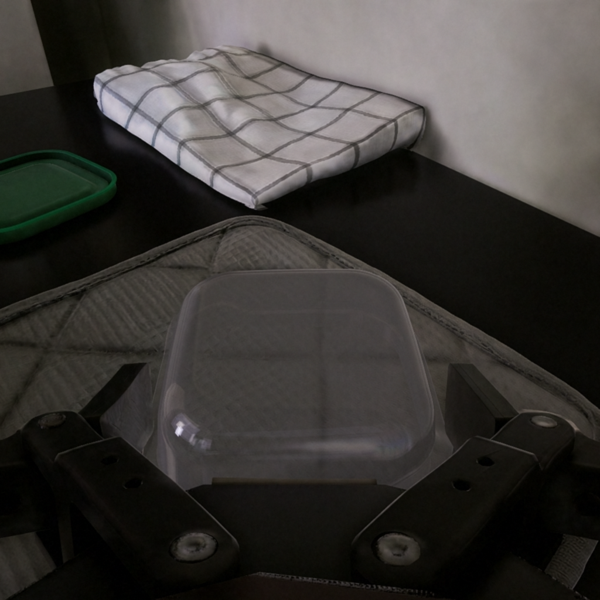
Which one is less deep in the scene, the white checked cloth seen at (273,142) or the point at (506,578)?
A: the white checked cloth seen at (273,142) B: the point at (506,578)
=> B
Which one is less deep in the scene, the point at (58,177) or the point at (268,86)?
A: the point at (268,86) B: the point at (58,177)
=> B
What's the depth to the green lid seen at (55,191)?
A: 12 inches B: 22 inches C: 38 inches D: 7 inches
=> A
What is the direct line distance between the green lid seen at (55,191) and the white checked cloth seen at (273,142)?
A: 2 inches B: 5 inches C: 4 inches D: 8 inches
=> B
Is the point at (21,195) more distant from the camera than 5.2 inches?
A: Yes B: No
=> A
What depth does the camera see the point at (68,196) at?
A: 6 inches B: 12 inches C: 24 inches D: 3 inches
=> B
